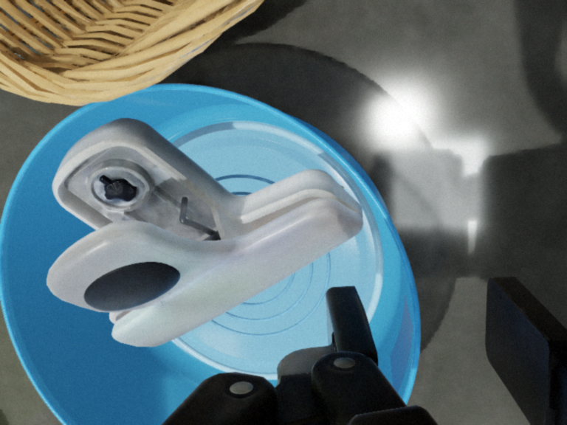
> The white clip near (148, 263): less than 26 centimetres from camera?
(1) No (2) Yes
2
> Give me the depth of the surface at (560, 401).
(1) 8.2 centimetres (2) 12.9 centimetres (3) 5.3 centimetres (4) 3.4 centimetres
2
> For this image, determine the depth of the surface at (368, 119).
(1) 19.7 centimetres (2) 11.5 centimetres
1
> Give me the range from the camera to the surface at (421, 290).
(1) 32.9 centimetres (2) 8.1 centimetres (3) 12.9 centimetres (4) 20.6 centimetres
4
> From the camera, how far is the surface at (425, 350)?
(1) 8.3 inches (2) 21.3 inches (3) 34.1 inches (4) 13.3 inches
1
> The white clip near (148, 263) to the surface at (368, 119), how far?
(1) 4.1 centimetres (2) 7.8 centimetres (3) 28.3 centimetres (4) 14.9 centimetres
2
